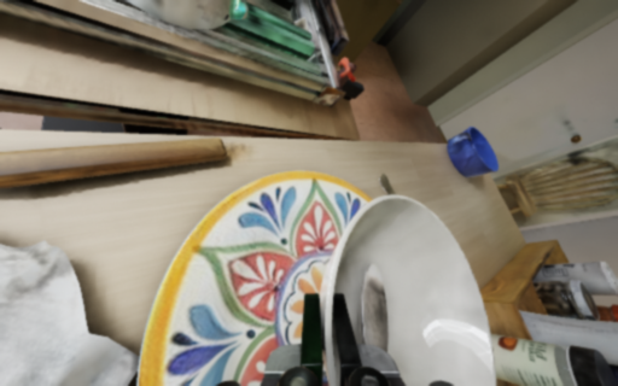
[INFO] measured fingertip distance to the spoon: 0.07m
